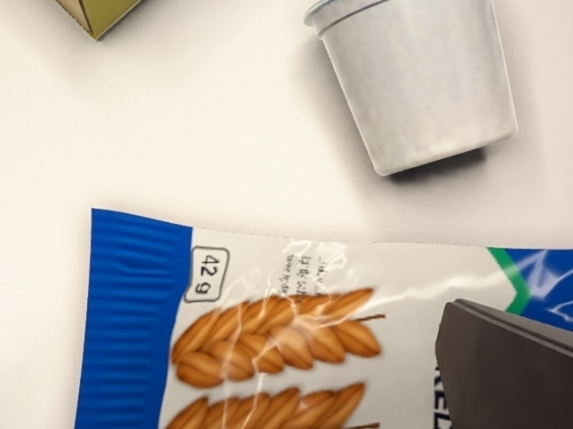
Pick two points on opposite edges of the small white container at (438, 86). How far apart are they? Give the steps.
Actual span ≈ 4.0 cm
Opposite edges: (341, 85), (500, 38)
Span in the image = √((500 - 341)² + (85 - 38)²) = 166 px
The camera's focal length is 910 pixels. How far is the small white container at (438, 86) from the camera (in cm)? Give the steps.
Distance from the camera = focal length × actual span / span in the image = 910 × 4.0 / 166 = 21.9 cm
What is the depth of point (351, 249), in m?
0.214
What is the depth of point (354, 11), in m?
0.217
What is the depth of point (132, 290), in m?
0.222
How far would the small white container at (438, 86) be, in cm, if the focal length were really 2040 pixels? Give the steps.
Distance from the camera = focal length × actual span / span in the image = 2040 × 4.0 / 166 = 49.2 cm
